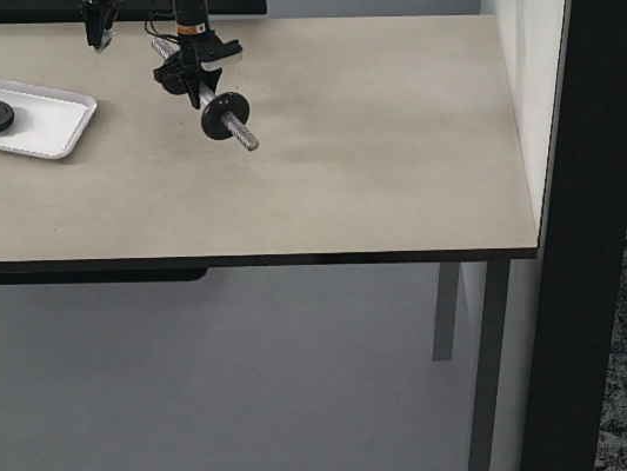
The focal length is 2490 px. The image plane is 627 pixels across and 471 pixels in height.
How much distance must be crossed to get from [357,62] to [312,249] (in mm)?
555

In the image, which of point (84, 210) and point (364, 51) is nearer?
point (84, 210)

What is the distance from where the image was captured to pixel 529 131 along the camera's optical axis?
4281mm

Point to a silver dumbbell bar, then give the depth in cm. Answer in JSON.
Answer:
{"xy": [241, 131], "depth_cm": 426.6}

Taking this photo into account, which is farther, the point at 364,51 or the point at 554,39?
the point at 364,51

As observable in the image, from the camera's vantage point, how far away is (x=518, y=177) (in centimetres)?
433.4

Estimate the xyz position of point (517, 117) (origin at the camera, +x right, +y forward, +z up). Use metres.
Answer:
(0.363, 4.444, 0.211)

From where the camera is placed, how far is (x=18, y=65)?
4.554 meters

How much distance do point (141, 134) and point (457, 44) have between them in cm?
64.9

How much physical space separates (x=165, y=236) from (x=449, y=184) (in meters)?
0.511

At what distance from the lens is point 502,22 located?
462.9 cm

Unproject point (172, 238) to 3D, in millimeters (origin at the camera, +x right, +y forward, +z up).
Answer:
(-236, 4172, -5)

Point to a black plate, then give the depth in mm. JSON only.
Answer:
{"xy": [209, 119], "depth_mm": 4291}

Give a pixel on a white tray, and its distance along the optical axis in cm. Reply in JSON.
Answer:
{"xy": [51, 121], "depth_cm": 441.3}

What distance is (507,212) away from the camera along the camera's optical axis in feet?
13.958

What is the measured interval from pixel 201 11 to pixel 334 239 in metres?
0.463

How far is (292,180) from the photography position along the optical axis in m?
4.307

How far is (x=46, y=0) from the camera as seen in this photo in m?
4.665

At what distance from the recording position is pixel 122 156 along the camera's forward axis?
4.348 metres
